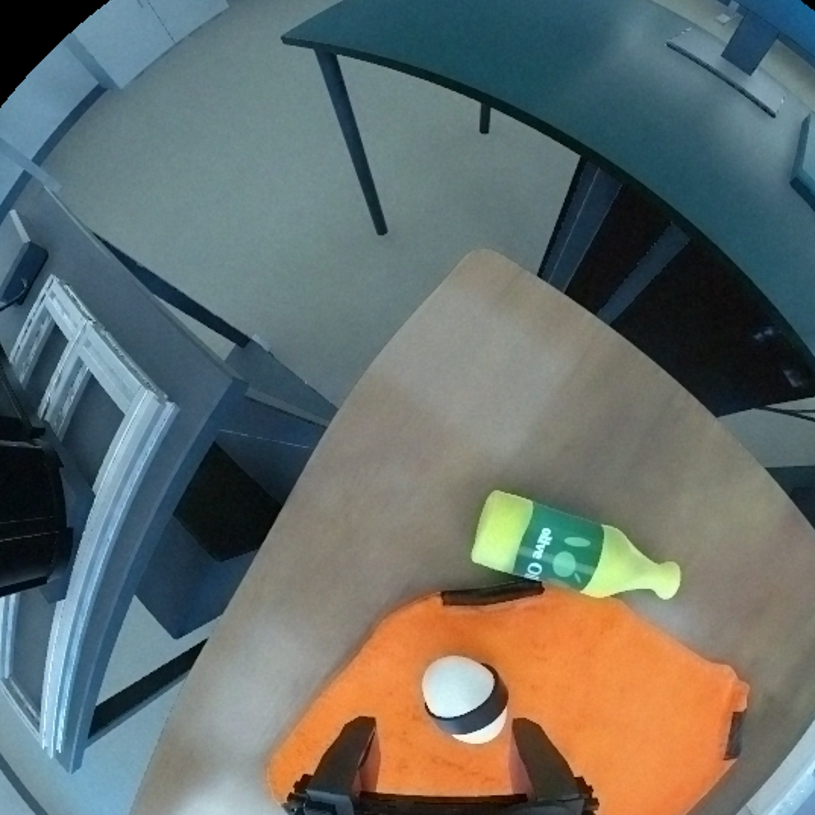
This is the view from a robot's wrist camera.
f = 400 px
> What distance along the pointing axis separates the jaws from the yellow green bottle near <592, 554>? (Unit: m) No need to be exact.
approximately 0.02m
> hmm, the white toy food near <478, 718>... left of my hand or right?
right
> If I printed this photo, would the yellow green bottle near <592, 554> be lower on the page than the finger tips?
no
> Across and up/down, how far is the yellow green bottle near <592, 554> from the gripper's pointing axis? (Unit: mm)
right by 62mm, up by 75mm
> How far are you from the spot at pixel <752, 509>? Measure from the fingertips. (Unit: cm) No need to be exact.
approximately 21cm
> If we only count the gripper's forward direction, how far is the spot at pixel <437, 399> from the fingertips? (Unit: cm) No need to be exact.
approximately 6cm
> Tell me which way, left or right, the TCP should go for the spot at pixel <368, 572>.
left
